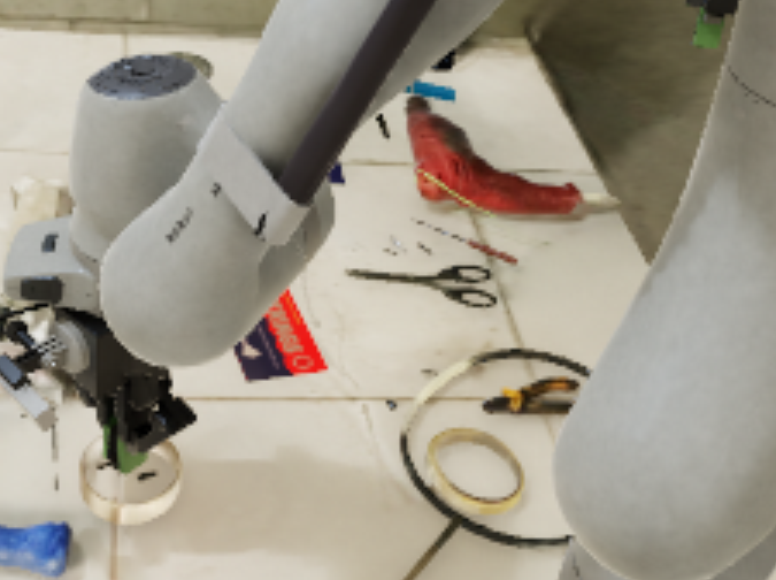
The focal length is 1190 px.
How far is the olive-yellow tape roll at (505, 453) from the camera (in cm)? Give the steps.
True size ≈ 9.1 cm
Edges: (438, 435), (509, 507)
Size in pixels = √((509 - 438)² + (507 - 435)²) = 101 px
Distance = focal length × true size / size in pixels = 1190 × 9.1 / 101 = 107.2 cm
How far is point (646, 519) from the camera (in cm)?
55.3
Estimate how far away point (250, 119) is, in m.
0.61
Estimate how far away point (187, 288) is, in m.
0.66
